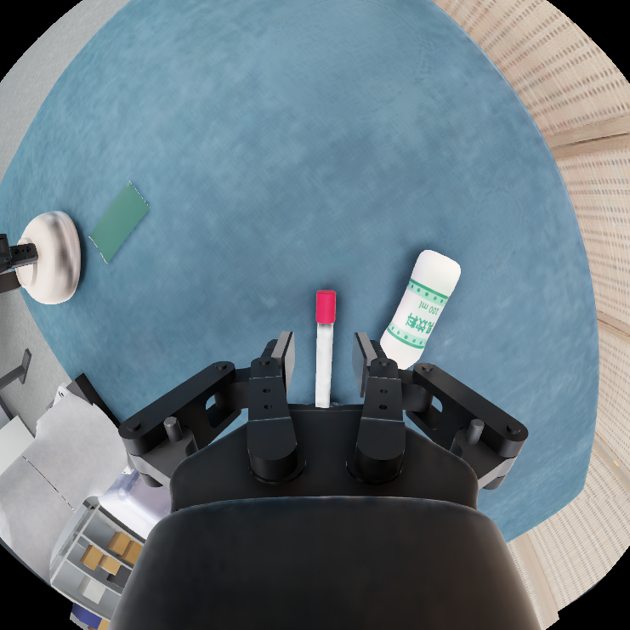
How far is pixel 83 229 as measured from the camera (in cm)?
22.3

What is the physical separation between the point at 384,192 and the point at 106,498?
0.786 m

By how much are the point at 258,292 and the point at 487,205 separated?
8.90 inches

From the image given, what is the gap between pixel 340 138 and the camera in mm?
190

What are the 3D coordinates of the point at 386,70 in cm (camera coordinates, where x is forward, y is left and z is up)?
(16.3, -6.4, 21.7)

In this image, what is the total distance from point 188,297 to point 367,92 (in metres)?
0.252

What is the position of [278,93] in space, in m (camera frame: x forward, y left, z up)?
(0.177, 0.032, 0.193)

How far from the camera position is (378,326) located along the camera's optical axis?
9.47 inches

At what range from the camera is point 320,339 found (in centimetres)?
23.0

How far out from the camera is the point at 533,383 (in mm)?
252

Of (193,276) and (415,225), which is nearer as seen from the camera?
(415,225)

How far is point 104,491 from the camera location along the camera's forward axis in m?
0.252

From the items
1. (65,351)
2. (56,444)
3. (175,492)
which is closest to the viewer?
(175,492)

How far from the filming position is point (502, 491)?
0.327m

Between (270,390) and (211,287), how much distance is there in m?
0.180

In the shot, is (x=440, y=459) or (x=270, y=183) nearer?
(x=440, y=459)

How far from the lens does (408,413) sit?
0.367ft
